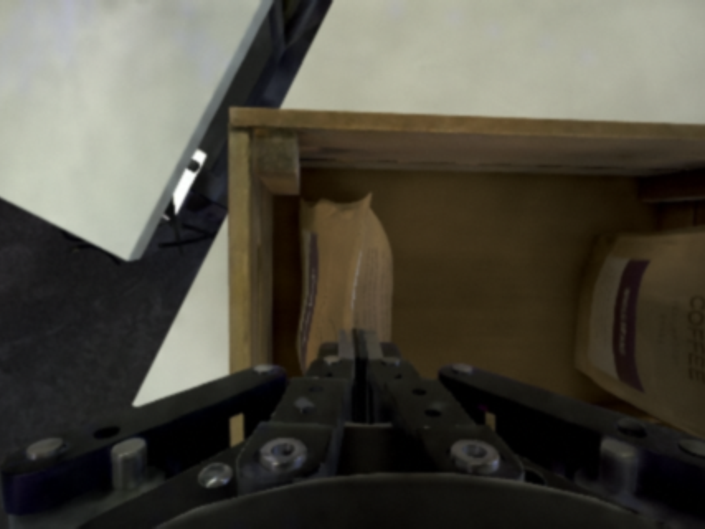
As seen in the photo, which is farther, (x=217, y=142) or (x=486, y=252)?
(x=217, y=142)

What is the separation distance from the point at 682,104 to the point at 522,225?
7.14 inches

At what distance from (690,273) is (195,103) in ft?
1.118

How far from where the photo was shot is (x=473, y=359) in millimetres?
354

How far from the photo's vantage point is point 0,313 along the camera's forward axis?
99.2cm

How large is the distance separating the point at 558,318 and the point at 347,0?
12.52 inches

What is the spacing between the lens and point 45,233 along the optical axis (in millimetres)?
990

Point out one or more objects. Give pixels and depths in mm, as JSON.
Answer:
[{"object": "brown paper bag", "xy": [347, 233], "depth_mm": 173}]

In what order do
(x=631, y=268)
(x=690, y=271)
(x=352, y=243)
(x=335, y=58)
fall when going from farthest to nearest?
1. (x=335, y=58)
2. (x=631, y=268)
3. (x=690, y=271)
4. (x=352, y=243)

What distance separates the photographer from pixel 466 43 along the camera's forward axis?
0.339m

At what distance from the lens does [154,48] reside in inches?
11.57

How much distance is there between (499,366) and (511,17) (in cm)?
29.3

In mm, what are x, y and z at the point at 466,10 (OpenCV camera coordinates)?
(93, -208, 336)

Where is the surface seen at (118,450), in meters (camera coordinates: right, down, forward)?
(-0.041, 0.032, 0.070)

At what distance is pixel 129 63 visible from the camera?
0.960 ft

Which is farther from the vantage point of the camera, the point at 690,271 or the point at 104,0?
the point at 104,0

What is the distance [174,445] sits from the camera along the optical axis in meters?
0.081

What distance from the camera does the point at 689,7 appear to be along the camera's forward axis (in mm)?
358
